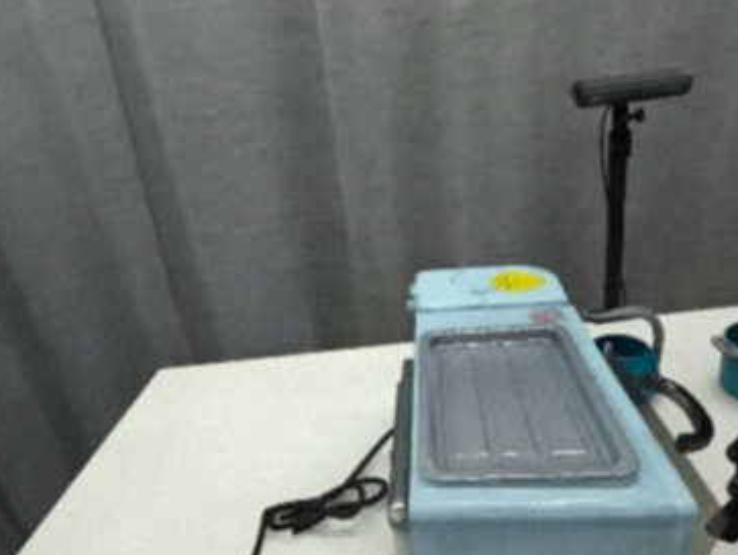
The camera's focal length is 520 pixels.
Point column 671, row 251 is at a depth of 112.7 cm.
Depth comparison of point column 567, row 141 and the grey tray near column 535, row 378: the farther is point column 567, row 141.
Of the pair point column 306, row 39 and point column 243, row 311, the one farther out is point column 243, row 311.
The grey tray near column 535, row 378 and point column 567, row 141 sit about 73.0 cm from each other.
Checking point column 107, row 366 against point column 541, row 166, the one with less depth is point column 541, row 166.
